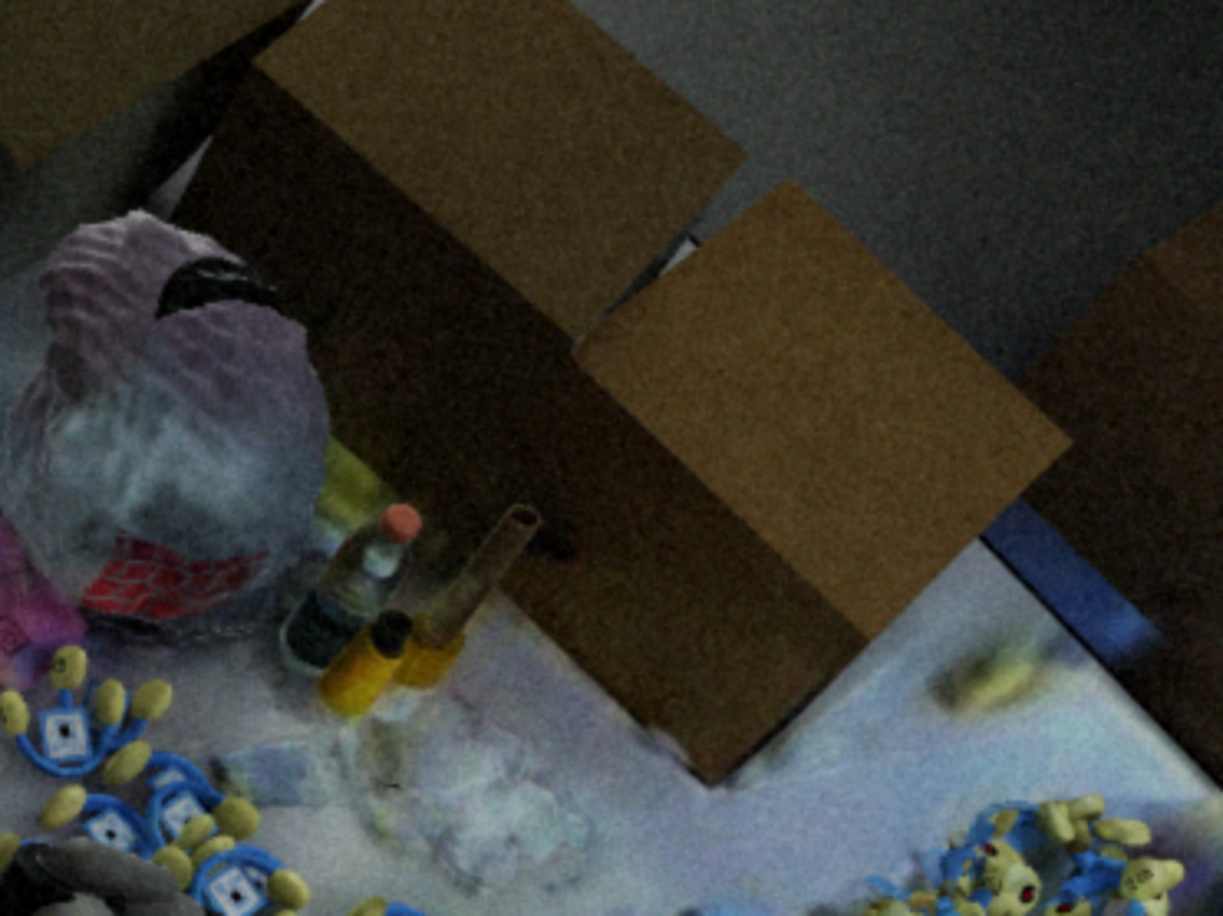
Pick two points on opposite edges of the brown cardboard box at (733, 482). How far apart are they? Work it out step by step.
Real size ≈ 48.7 cm
Edges: (565, 651), (919, 298)
Size in pixels = √((919 − 565)² + (651 − 298)²) = 500 px
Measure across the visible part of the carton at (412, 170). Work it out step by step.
Real size ≈ 39.4 cm
Edges: (278, 39), (583, 336)
Size in pixels = √((583 − 278)² + (336 − 39)²) = 426 px
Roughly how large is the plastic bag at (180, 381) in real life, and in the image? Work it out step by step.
Real size ≈ 36.3 cm
Edges: (125, 628), (212, 240)
Size in pixels = √((212 − 125)² + (628 − 240)²) = 398 px
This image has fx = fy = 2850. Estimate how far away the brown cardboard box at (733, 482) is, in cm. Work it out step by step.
Depth = focal length × real size ÷ size in pixels = 2850 × 48.7 ÷ 500 = 277.6 cm
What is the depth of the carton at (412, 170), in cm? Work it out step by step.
Depth = focal length × real size ÷ size in pixels = 2850 × 39.4 ÷ 426 = 263.6 cm
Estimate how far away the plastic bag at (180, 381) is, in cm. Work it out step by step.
Depth = focal length × real size ÷ size in pixels = 2850 × 36.3 ÷ 398 = 259.9 cm
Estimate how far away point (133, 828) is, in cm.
246.6
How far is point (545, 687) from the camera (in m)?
2.74
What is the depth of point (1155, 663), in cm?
307.9
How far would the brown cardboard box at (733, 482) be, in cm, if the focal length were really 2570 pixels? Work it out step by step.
Depth = focal length × real size ÷ size in pixels = 2570 × 48.7 ÷ 500 = 250.3 cm
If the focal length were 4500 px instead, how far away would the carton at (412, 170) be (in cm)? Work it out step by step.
Depth = focal length × real size ÷ size in pixels = 4500 × 39.4 ÷ 426 = 416.2 cm
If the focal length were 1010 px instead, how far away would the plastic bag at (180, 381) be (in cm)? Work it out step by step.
Depth = focal length × real size ÷ size in pixels = 1010 × 36.3 ÷ 398 = 92.1 cm
